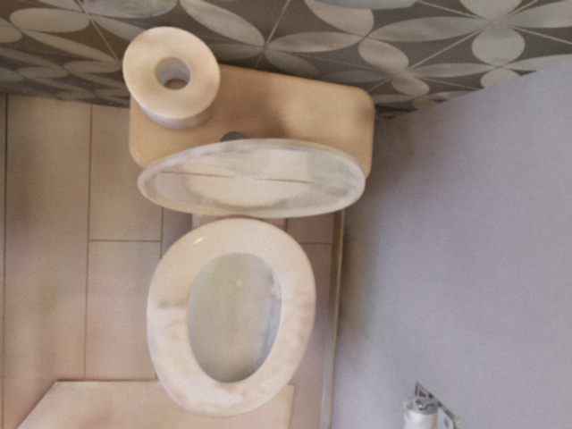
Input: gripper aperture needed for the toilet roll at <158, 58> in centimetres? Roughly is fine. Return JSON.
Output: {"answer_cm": 11}
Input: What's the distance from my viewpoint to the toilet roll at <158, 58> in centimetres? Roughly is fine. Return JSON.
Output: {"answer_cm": 46}
